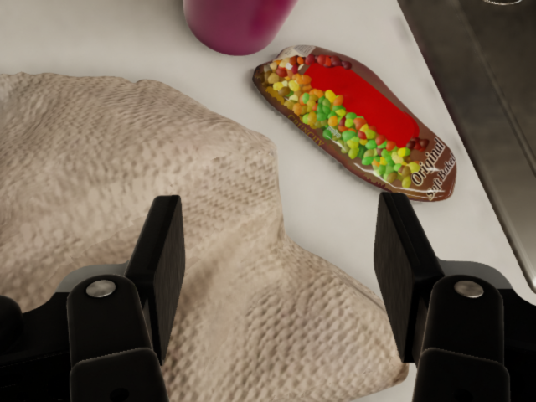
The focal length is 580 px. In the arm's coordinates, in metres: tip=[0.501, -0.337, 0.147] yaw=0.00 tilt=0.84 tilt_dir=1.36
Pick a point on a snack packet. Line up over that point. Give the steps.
Snack packet: pixel (352, 106)
Spot straight below the gripper: (218, 297)
Gap right in the picture ≈ 0.075 m
Gap up in the picture ≈ 0.114 m
Picture right, in the arm's axes = (cos(yaw), sin(yaw)) = (cos(0.00), sin(0.00)) = (1.000, 0.000)
Picture up, in the arm's axes = (-sin(yaw), cos(yaw)) = (0.000, 1.000)
Move = gap right * picture right + gap up * picture up = 0.075 * (1.000, 0.000) + 0.114 * (0.000, 1.000) = (0.075, 0.114) m
Target = tip + move = (0.501, -0.337) + (0.075, 0.114) = (0.576, -0.223) m
Length of the move = sqrt(0.075^2 + 0.114^2) = 0.136 m
Lined up to begin with (within 0.02 m)? 0.136 >= 0.02, so no
